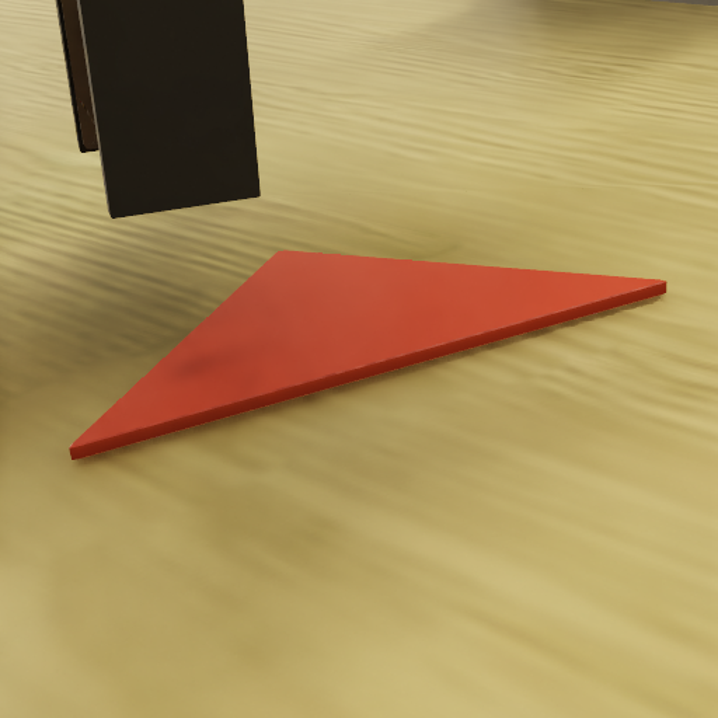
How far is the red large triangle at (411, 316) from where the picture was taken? 25.5 centimetres.
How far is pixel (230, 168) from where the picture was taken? 22.9 centimetres.
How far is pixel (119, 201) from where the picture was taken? 22.5 centimetres.
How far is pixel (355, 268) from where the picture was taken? 27.8 centimetres.
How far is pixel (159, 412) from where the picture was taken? 23.1 centimetres.
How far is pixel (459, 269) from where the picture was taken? 27.3 centimetres.
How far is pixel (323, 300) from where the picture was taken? 26.5 centimetres.
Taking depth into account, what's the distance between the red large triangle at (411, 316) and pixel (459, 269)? 2.2 centimetres.
